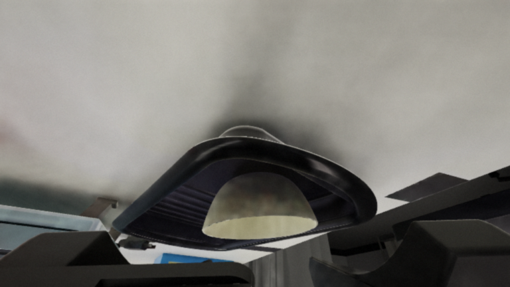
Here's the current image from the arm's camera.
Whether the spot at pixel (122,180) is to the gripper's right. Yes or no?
No.
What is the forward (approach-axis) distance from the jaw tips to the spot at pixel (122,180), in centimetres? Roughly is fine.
That'd be 5 centimetres.
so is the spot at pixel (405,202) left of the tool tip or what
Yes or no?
No.
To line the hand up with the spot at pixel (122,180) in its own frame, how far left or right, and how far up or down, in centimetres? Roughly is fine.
Go 13 centimetres left and 4 centimetres up.
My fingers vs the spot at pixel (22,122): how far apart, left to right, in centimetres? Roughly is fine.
15 centimetres left, roughly.
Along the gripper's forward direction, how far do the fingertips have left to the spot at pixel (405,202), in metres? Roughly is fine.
About 0.06 metres, forward only.
